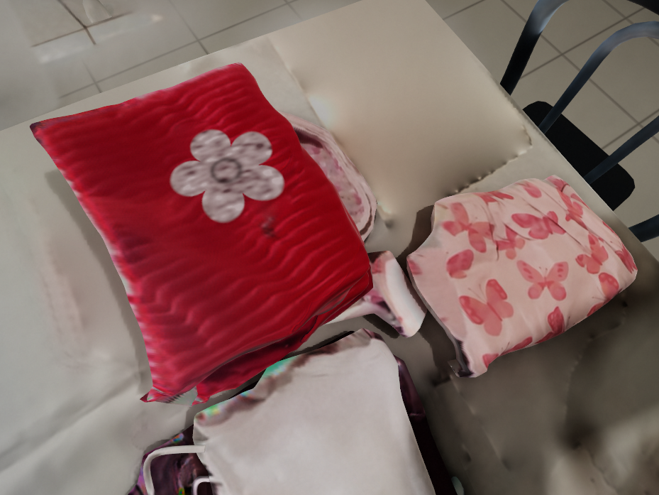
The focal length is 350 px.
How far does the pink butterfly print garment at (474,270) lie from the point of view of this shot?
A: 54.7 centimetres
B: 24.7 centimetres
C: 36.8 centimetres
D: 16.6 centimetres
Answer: C
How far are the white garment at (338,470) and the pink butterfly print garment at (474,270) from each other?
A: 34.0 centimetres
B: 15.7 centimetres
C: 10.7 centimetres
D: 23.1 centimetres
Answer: D
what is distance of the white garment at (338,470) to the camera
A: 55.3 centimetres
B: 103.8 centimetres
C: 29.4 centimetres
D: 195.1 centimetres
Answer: C
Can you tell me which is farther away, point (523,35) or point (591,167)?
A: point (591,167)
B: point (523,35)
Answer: A
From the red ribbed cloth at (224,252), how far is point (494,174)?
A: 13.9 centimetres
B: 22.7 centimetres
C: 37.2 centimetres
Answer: C
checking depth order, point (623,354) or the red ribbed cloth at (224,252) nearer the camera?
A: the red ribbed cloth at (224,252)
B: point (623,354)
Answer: A
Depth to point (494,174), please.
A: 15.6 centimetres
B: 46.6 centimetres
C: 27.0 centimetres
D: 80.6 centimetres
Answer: B
